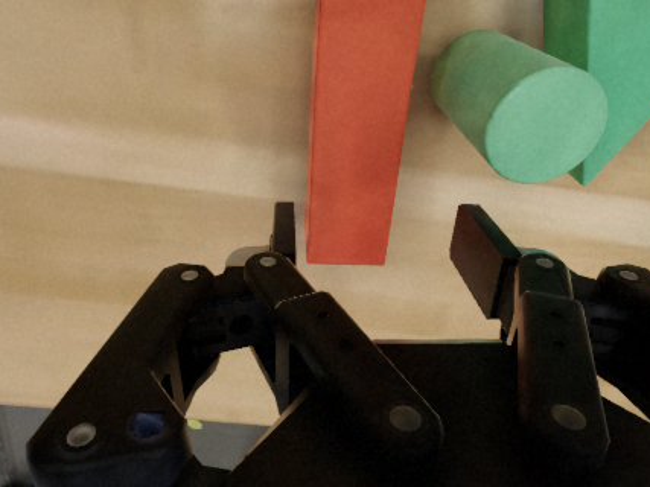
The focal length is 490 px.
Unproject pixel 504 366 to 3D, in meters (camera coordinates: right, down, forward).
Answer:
(0.034, 0.024, 0.096)

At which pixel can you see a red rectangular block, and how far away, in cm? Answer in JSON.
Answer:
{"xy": [347, 178], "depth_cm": 20.2}

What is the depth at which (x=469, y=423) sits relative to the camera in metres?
0.08

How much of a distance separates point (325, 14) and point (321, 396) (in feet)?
0.44

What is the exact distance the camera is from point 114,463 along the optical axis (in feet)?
0.23

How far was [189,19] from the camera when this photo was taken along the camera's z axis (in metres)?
0.20

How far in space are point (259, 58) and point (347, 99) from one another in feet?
0.17

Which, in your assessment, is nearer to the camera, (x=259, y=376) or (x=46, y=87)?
(x=46, y=87)

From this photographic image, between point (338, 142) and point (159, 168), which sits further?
point (159, 168)

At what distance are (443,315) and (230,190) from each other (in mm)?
146

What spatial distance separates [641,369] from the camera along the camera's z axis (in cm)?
12.6

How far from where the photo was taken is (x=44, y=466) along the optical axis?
0.224 feet

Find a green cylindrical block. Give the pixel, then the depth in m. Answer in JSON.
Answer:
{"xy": [551, 124], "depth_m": 0.157}

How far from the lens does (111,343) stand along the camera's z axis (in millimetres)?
91

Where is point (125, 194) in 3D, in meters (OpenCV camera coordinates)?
(-0.099, -0.025, 0.239)

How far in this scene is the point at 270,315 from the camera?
10.6 centimetres

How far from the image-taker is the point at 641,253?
0.28m

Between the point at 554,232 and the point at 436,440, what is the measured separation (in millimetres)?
226

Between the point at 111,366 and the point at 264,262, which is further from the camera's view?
the point at 264,262
